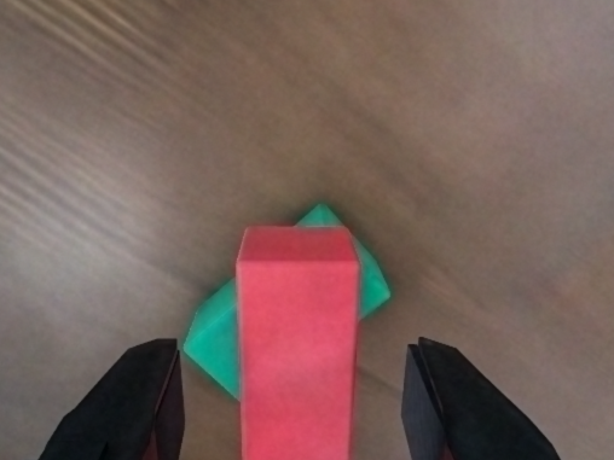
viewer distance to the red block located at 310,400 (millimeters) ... 127
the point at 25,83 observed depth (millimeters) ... 158
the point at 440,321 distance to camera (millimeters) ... 188
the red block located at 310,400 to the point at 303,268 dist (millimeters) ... 36
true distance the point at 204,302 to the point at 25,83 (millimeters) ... 93
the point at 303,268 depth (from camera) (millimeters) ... 116
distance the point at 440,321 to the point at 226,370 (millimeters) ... 82
